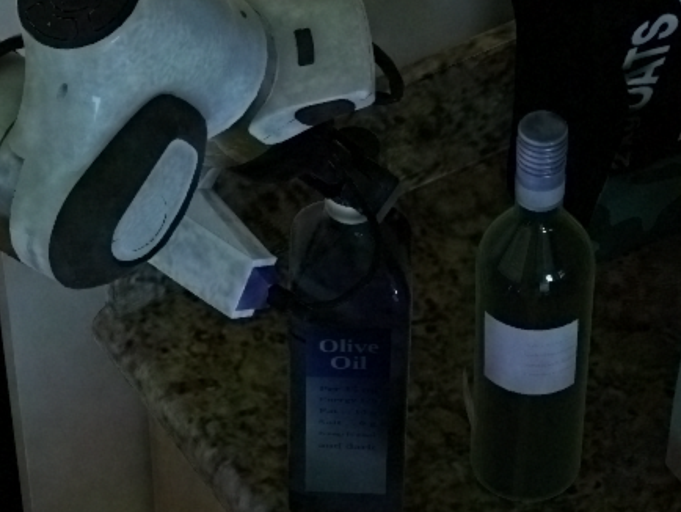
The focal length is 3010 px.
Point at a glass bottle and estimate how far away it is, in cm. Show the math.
Position in the image: (549, 319)
Edge pixels: (475, 301), (592, 310)
Span in pixels = √((592 − 475)² + (310 − 301)²) = 117 px
Real span ≈ 7.3 cm
Depth = focal length × real span ÷ span in pixels = 3010 × 7.3 ÷ 117 = 187.8 cm
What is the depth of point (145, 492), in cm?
231.1
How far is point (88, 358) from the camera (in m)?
2.183
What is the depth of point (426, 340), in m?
2.109
